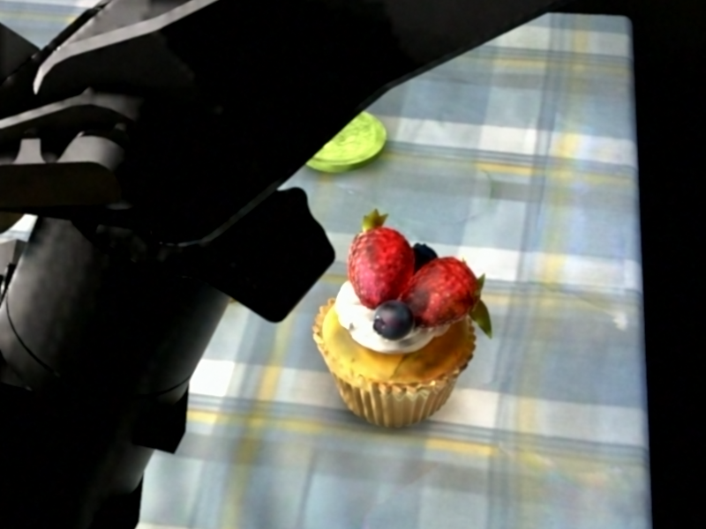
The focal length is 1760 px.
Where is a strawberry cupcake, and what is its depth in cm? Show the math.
Pixel: (412, 343)
Edge pixels: (338, 295), (466, 367)
Size in the image = √((466 - 338)² + (367 - 295)²) = 147 px
True size ≈ 5.7 cm
Depth = focal length · true size / size in the image = 1760 · 5.7 / 147 = 68.2 cm
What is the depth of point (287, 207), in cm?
45.6
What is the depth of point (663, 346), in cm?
159.2
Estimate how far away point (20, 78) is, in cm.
44.2
